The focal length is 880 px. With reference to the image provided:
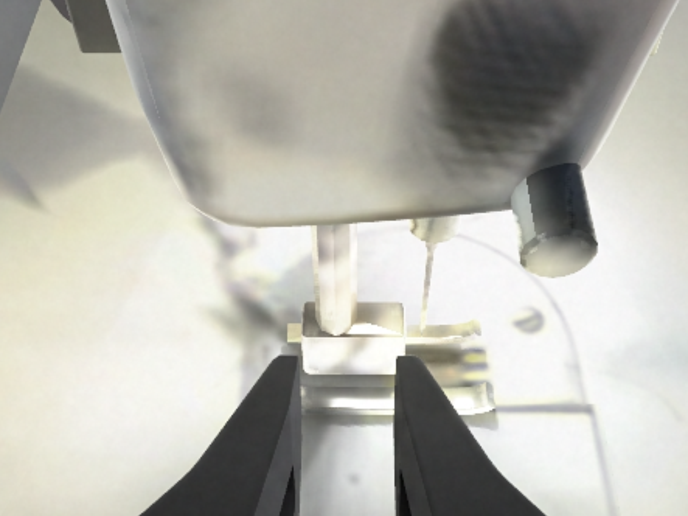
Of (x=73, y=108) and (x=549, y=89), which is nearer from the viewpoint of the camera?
(x=549, y=89)

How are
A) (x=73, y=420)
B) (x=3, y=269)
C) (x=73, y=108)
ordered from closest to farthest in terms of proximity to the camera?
(x=73, y=420) → (x=3, y=269) → (x=73, y=108)

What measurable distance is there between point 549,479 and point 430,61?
0.309 ft

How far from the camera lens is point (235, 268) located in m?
0.176

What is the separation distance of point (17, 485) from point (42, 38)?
12.2cm

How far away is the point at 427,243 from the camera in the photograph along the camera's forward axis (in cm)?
13.2

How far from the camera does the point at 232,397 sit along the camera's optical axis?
0.158m

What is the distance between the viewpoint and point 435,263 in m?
0.177

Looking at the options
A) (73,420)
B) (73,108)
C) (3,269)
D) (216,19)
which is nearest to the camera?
(216,19)

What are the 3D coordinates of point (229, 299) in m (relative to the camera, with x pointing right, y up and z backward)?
(-0.022, -0.008, -0.172)

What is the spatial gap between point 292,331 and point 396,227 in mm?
37

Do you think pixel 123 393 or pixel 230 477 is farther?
pixel 123 393

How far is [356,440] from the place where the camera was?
0.152 metres

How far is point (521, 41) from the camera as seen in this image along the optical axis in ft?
0.244

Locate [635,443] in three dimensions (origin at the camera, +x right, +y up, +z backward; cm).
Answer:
(5.1, -3.2, -15.1)

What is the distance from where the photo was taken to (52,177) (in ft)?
0.631

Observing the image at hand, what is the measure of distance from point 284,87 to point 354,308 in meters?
0.073

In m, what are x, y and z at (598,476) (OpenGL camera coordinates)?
(0.043, -0.037, -0.147)

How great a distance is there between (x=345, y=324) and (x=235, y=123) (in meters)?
0.071

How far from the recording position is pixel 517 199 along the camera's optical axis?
0.282ft

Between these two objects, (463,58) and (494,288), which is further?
(494,288)

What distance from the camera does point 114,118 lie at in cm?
20.4
